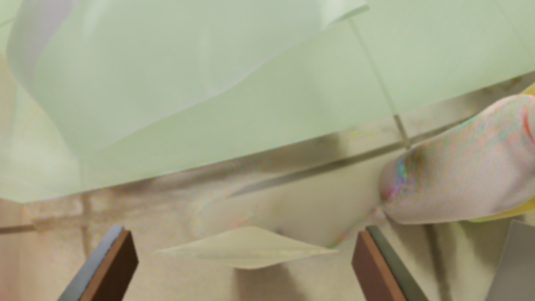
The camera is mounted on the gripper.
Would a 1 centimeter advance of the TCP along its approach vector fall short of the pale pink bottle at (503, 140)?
Yep.
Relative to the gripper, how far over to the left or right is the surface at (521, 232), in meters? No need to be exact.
Right: 0.28 meters.
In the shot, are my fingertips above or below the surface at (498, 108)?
Below.
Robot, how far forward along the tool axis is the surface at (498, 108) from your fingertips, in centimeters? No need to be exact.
~4 centimeters.
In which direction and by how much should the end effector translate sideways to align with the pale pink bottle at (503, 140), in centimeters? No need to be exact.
Right: 12 centimeters.
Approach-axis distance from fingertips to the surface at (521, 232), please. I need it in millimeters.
~82 millimeters.
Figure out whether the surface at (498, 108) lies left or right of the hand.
Right.
